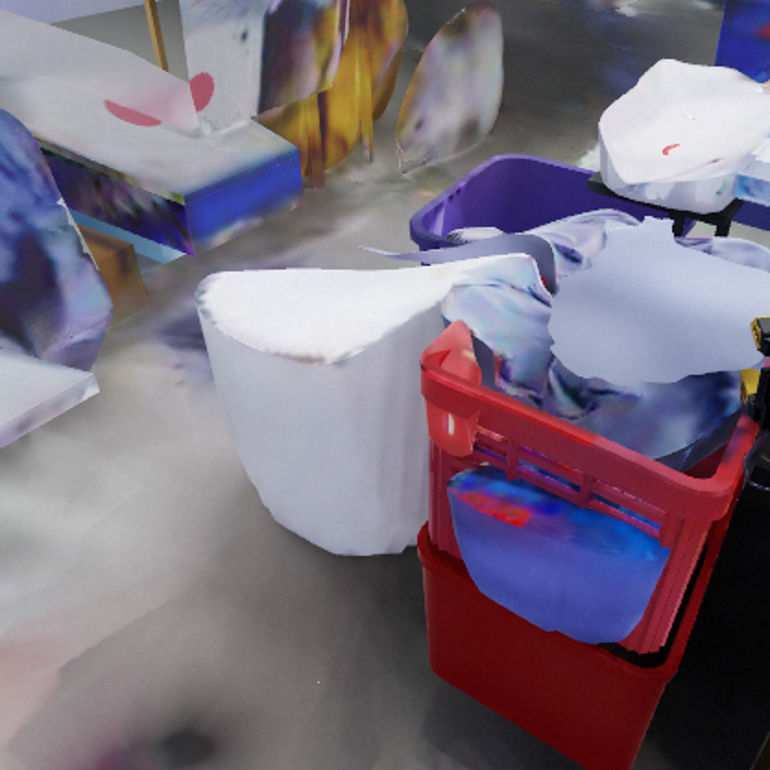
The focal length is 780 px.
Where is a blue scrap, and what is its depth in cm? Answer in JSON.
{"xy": [597, 601], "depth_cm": 90.9}
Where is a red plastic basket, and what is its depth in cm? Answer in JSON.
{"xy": [684, 505], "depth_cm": 80.0}
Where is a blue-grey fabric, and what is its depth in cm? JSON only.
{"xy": [619, 327], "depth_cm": 96.8}
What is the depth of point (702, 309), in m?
1.011
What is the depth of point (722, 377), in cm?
106.2
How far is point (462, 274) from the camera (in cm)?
110.4
